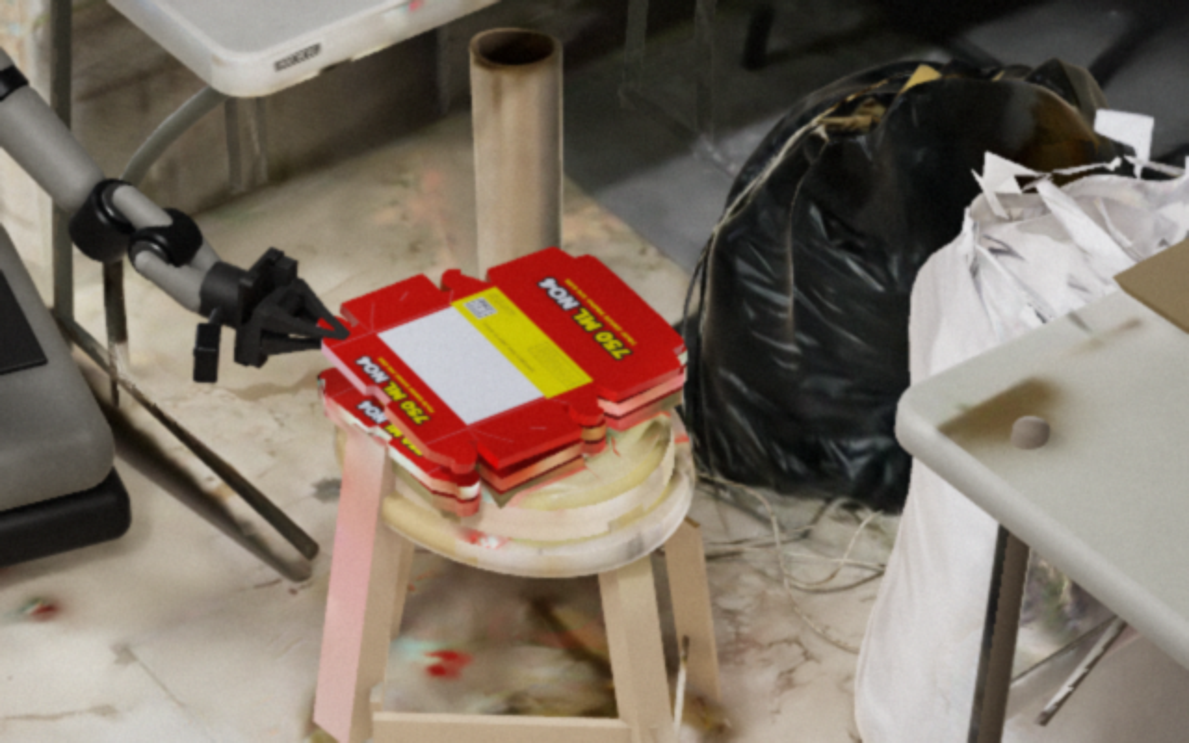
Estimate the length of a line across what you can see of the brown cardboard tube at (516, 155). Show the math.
Real span ~ 9.9 cm
Edges: (474, 155), (562, 155)
Span in the image = 562 - 474 = 88 px
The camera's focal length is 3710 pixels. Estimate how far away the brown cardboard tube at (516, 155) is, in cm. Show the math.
Depth = focal length * real span / span in the image = 3710 * 9.9 / 88 = 417.4 cm
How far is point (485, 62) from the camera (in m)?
4.030
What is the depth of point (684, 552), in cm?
370.9
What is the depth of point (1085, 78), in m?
3.897
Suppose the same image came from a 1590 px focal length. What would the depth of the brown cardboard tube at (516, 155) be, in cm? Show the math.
Depth = focal length * real span / span in the image = 1590 * 9.9 / 88 = 178.9 cm
